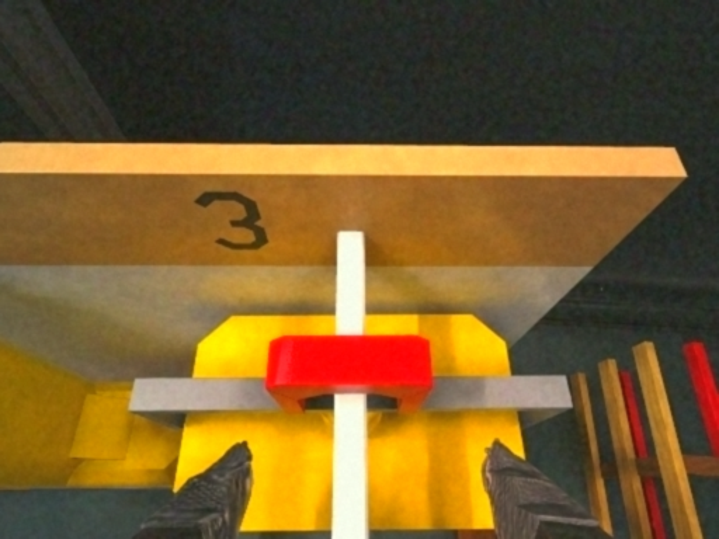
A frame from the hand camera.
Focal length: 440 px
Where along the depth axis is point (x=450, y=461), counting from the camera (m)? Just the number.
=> 0.155
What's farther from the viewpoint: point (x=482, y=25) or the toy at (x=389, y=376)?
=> point (x=482, y=25)
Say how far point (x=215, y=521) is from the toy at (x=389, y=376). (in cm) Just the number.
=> 4.7
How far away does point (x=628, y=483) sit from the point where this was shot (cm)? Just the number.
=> 24.6
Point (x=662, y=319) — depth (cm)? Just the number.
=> 31.7
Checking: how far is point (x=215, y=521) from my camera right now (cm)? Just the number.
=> 9.2
